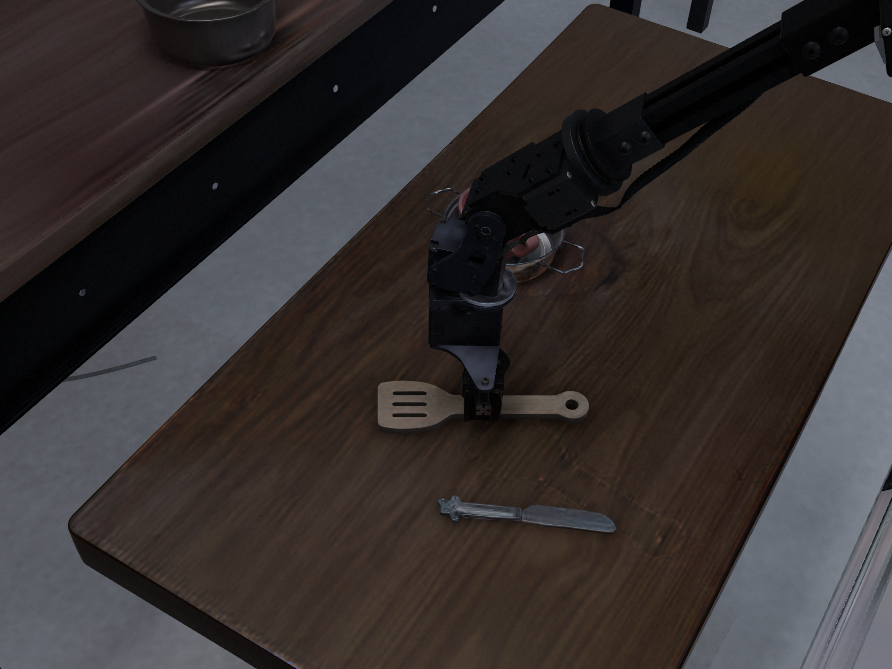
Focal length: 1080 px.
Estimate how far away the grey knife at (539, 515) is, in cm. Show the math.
Real size ≈ 11.6 cm
Edge pixels: (440, 508), (611, 520)
Apparent size = √((611 − 440)² + (520 − 508)²) = 171 px
Depth = focal length × real size ÷ apparent size = 1080 × 11.6 ÷ 171 = 73.3 cm
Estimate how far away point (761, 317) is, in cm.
86.9
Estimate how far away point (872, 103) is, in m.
1.074
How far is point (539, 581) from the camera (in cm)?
70.0
